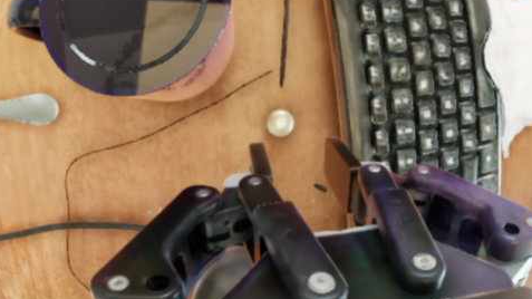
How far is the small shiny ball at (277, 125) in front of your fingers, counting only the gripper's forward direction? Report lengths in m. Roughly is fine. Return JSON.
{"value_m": 0.05}

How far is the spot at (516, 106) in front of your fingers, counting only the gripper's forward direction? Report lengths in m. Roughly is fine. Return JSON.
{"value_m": 0.04}

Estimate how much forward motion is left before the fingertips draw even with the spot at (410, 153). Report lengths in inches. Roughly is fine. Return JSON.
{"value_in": 1}

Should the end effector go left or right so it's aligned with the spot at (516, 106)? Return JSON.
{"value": "right"}

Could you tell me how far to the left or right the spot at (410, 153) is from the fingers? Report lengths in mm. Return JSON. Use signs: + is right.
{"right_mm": 83}

